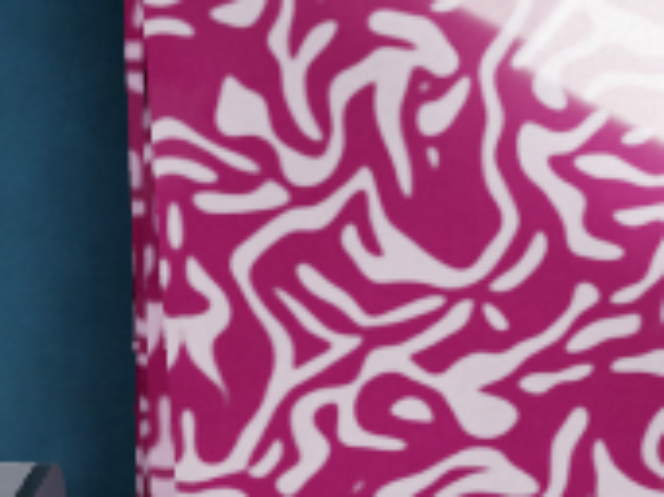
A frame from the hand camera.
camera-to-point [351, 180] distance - 139 millimeters
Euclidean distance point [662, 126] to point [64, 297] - 61 millimeters
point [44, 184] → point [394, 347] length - 40 millimeters
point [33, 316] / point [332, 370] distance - 35 millimeters
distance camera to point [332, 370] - 143 millimeters
